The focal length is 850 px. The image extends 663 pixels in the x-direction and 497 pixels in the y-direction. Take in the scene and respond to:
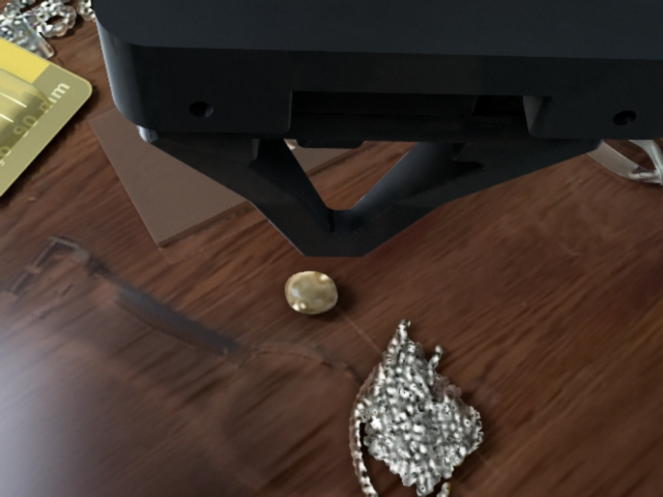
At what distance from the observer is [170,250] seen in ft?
0.80

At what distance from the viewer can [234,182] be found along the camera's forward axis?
140mm

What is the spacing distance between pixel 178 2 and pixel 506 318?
174 mm

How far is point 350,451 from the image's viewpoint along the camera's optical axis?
0.22 meters

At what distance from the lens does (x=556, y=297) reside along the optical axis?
0.793 feet

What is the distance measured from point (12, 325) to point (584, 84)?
187 millimetres

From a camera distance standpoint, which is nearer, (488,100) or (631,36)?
(631,36)

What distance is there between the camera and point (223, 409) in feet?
0.73

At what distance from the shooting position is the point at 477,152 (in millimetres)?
123

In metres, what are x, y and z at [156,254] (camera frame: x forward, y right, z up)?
(0.243, -0.050, -0.002)

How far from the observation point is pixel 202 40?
0.263 feet

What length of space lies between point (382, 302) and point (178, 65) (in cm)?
16.3

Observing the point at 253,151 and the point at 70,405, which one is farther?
the point at 70,405

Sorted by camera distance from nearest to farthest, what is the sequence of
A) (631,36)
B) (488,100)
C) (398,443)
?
(631,36)
(488,100)
(398,443)

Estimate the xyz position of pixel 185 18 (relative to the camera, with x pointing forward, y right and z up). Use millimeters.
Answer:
(81, -14, 22)

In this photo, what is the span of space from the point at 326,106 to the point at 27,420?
14.7cm

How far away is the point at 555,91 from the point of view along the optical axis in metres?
0.09

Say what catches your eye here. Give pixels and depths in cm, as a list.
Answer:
- silver chain (406, 386): 22.1 cm
- gold trinket (309, 289): 23.0 cm
